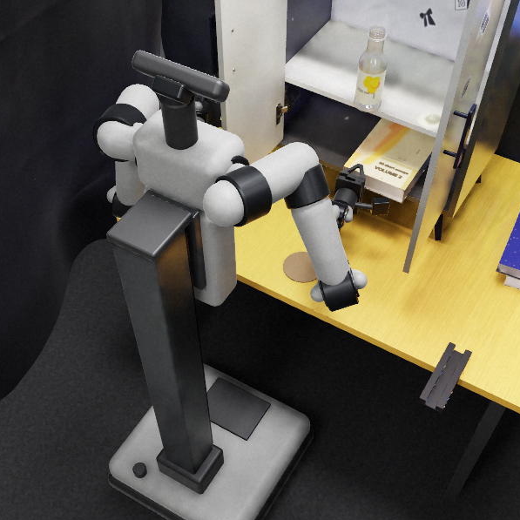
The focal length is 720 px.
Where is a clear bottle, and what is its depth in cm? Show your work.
Location: (373, 75)
Edge pixels: (366, 112), (377, 25)
Span in pixels = √((377 − 366)² + (112 − 25)²) = 88 px
Real span ≈ 19.9 cm
Distance = focal length × real span / span in pixels = 720 × 19.9 / 88 = 162.8 cm
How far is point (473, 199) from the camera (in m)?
2.050
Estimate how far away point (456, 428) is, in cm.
245.5
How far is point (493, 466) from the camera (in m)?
2.373
